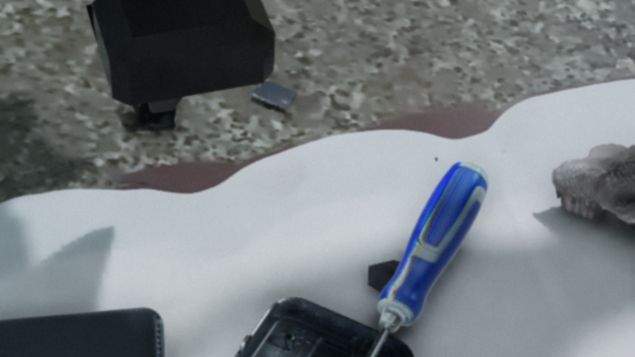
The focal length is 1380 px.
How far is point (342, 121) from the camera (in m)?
0.674
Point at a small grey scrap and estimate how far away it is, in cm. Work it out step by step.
Position in the image: (282, 96)
Opposite edges: (257, 87), (291, 101)
Apparent size = √((291 - 257)² + (101 - 87)²) = 37 px
Physical size ≈ 1.9 cm
Depth = focal length · physical size / apparent size = 1380 · 1.9 / 37 = 70.9 cm
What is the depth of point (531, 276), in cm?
60.8
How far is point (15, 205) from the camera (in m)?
0.645
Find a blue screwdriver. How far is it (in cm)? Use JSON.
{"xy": [412, 291], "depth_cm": 57.9}
